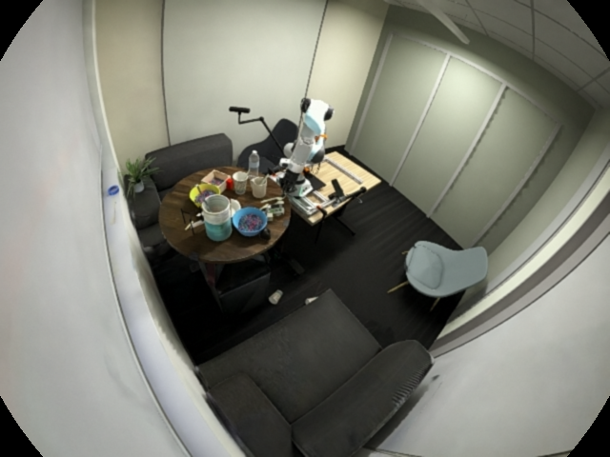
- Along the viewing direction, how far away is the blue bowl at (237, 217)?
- 3.9 feet
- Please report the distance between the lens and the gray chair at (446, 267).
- 7.4 feet
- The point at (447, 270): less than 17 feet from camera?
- Yes
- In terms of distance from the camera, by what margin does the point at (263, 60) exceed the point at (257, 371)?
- 2.6 feet
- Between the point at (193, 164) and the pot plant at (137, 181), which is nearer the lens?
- The pot plant at (137, 181)
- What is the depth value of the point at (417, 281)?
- 6.9 feet
